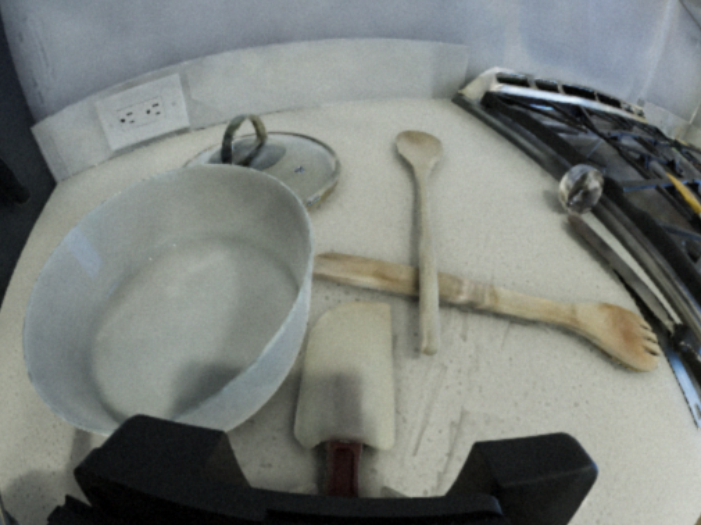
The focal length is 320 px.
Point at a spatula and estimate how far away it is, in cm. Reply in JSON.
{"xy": [350, 338], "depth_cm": 18.7}
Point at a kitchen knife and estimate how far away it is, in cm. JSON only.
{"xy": [21, 196], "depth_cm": 21.8}
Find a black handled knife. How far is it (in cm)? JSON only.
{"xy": [691, 350], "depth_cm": 17.2}
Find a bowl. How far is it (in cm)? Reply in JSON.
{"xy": [214, 254], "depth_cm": 22.4}
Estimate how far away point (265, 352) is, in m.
0.114
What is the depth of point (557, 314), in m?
0.196
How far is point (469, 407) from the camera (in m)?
0.171
